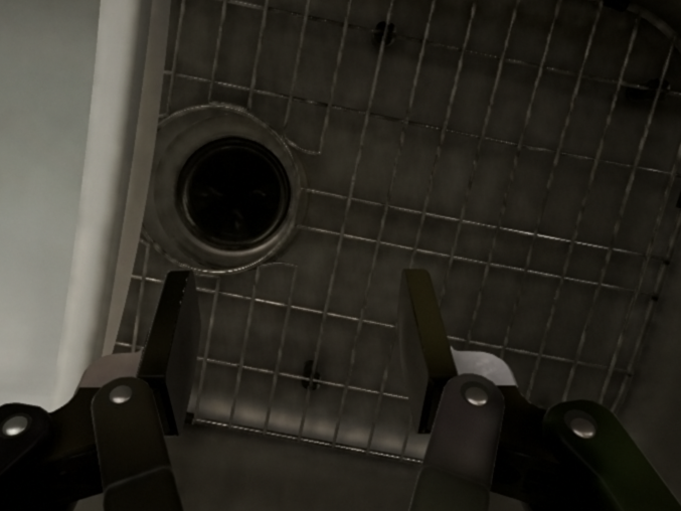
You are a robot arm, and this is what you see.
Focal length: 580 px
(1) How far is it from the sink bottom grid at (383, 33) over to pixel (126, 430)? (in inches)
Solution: The distance is about 13.3 inches.
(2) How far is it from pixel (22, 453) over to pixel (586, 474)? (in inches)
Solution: The distance is about 3.9 inches.
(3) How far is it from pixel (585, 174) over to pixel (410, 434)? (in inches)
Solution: The distance is about 9.6 inches.
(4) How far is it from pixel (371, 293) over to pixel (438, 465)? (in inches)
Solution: The distance is about 13.8 inches.
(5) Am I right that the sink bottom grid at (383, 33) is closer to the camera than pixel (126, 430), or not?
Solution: No
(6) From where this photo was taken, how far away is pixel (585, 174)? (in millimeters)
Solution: 442 millimeters from the camera.
